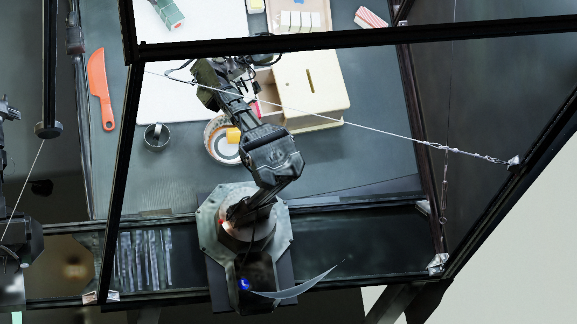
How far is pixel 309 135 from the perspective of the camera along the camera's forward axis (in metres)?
3.61

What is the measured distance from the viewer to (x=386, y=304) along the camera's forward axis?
386.0 cm

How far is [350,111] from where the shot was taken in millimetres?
3649

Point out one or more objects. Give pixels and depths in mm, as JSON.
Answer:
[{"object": "red striped slab", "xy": [379, 23], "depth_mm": 3700}, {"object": "round metal cutter", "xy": [157, 134], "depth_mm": 3486}, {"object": "red knife", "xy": [92, 69], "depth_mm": 3591}]

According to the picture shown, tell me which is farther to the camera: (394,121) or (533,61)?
(394,121)

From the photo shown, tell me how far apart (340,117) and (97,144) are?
21.47 inches

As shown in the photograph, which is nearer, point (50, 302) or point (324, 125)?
point (50, 302)

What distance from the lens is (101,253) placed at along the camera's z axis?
3.45 meters

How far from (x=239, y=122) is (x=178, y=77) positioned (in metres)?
0.51

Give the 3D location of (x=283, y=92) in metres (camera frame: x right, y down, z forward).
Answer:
(-0.011, -0.153, 3.520)

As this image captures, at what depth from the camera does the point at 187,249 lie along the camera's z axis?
3478mm

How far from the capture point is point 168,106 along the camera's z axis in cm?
358.1

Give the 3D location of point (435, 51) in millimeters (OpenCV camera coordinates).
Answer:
(320, -239, 3490)

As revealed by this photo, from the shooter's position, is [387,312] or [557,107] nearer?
[557,107]

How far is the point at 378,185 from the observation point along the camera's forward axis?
359.5 centimetres

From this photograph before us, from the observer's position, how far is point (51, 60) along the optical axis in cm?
252.5

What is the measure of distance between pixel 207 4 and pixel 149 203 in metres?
0.50

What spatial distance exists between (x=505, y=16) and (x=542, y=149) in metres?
0.31
